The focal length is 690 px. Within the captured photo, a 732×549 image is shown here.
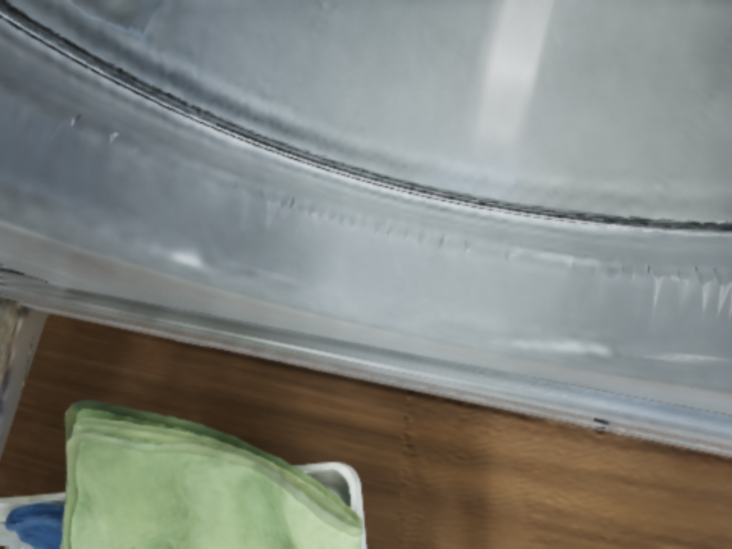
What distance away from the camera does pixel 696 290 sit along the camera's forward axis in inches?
6.83

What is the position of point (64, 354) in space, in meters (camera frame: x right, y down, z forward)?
(-0.134, 0.036, 0.306)

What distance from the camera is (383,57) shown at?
18.1cm

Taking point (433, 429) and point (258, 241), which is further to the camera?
point (433, 429)

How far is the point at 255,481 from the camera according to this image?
0.653ft

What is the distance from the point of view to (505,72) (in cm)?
18.4

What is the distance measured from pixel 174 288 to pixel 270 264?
0.038 metres

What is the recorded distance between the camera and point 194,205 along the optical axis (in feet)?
0.577

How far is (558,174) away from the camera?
0.177 metres

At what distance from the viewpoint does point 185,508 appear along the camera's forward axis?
0.652 ft

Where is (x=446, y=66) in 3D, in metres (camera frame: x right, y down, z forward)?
(0.021, -0.055, 0.184)

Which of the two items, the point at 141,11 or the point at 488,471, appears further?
the point at 488,471

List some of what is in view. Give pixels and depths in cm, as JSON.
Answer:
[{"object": "washing machine", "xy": [607, 305], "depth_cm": 18.1}]

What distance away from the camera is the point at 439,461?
26.2 centimetres

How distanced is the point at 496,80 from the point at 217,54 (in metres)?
0.072

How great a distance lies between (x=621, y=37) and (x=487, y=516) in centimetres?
16.8

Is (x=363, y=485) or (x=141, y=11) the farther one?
(x=363, y=485)

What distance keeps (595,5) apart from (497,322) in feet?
0.288
